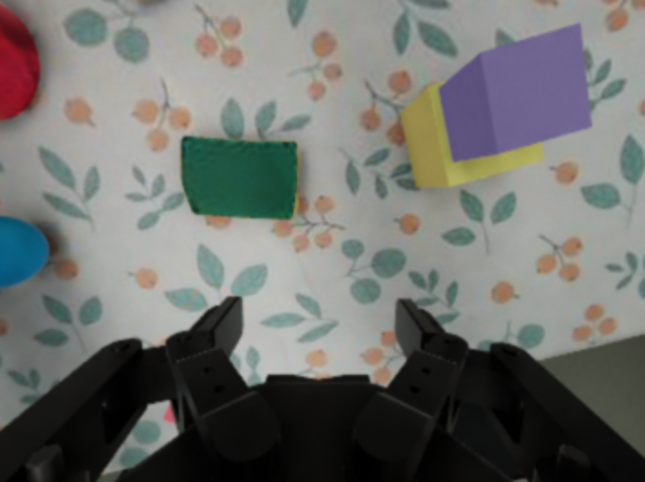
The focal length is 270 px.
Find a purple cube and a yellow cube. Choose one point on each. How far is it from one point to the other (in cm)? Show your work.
Purple cube: at (531, 102), depth ≈ 13.8 cm
Yellow cube: at (429, 110), depth ≈ 19.2 cm
Gap in the image plane ≈ 3.8 cm
Depth gap = 19.2 - 13.8 = 5.4 cm
Distance = √(gap in the image plane² + depth gap²) = √(3.8² + 5.4²) = 6.6 cm
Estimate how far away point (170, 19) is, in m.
0.23
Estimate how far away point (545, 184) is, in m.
0.27
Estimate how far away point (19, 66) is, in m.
0.22
